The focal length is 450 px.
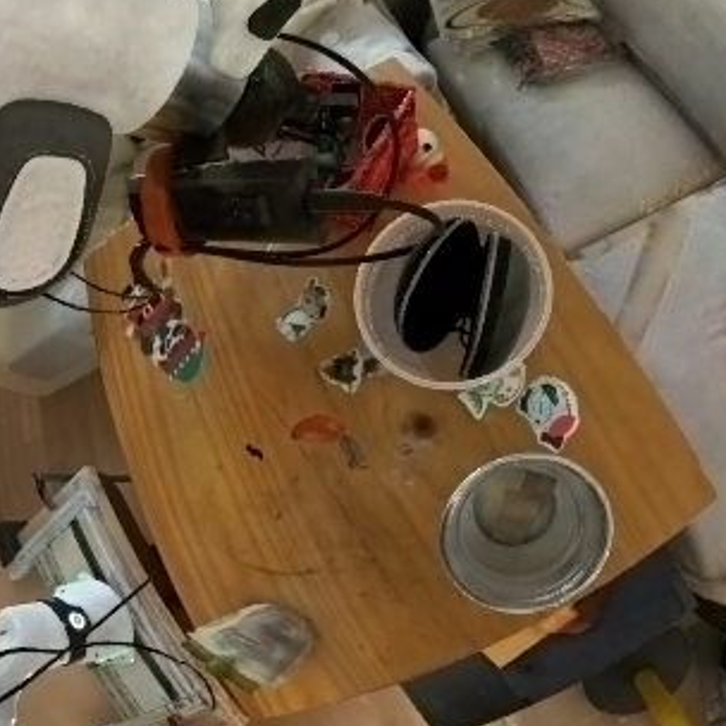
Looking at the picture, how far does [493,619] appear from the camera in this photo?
0.334 m

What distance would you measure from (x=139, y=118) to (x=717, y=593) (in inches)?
48.54

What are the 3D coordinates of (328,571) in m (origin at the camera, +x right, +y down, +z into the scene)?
(-0.034, 0.189, 0.380)

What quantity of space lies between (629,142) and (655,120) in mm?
115

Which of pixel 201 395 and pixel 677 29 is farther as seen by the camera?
pixel 677 29

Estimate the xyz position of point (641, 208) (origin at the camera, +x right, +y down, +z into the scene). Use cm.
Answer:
(66.4, -35.3, 88.5)

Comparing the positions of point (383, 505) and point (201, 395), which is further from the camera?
point (201, 395)

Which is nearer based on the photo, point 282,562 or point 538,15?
point 282,562

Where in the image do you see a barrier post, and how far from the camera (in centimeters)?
[634, 672], 93.7 centimeters

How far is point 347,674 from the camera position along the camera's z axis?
1.170 ft

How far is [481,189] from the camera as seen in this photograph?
0.404m

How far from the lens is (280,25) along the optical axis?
7.11 inches

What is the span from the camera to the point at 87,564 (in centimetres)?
72.6

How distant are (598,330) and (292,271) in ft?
0.972

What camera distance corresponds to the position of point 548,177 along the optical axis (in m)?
0.975

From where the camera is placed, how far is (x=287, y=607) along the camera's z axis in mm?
383

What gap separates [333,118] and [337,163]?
0.096m

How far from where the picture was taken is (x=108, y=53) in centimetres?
12.7
